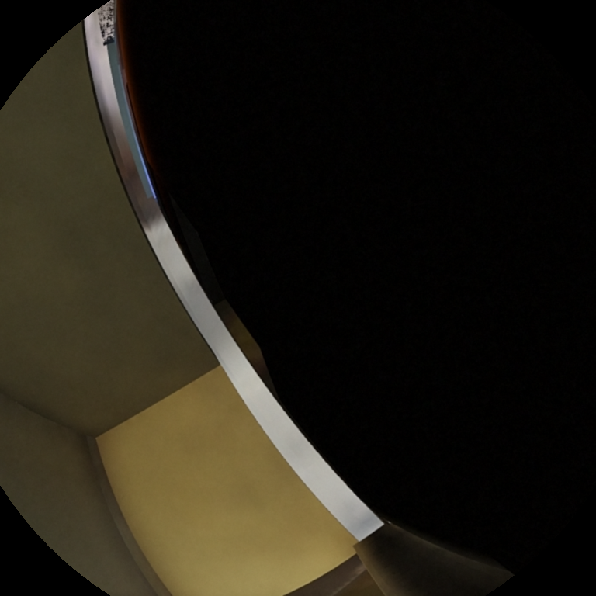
> What is the depth value of point (285, 202)? Use centimeters.
15.6 centimeters
> Find the distance between point (472, 102) and the camera. Use centimeters.
4.0 centimeters
> Tell me how far into the scene point (356, 326) sits, measured from the camera. Use centimeters.
16.0 centimeters
> Please compare point (100, 290) and point (343, 200) and say which is nearer to the camera.
Point (343, 200)
